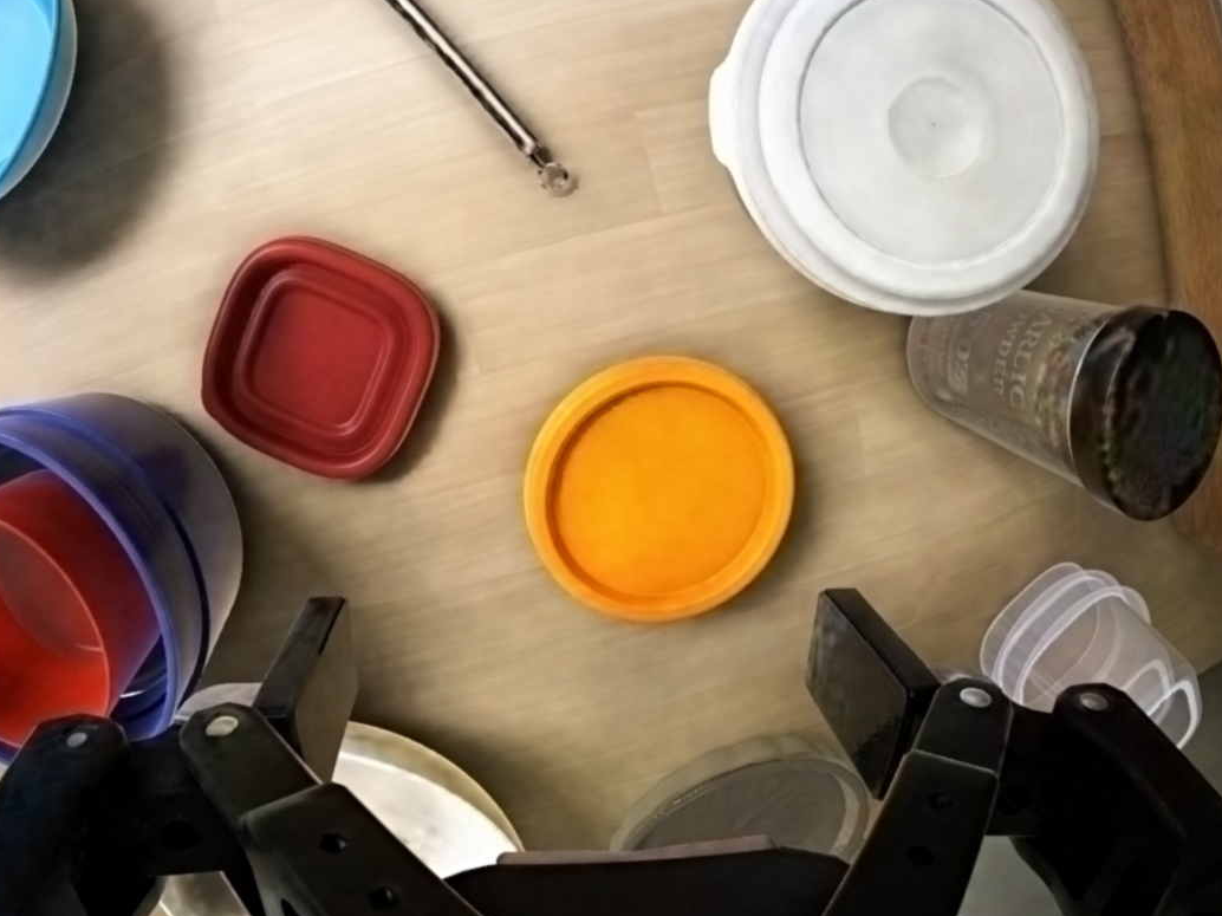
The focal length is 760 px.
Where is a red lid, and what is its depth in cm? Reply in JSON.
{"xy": [293, 324], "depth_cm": 22.1}
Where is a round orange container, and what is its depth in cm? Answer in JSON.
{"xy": [635, 441], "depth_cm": 20.9}
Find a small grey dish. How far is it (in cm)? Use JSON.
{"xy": [819, 799], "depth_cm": 26.2}
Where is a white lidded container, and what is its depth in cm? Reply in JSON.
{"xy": [884, 80], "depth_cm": 13.7}
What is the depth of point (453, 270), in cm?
22.4
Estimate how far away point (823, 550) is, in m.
0.246
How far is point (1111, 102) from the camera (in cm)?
21.0
